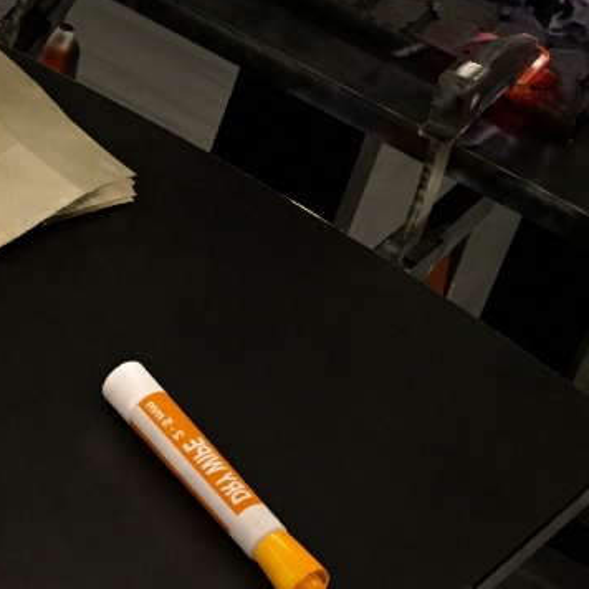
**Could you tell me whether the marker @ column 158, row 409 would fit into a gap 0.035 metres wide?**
Yes.

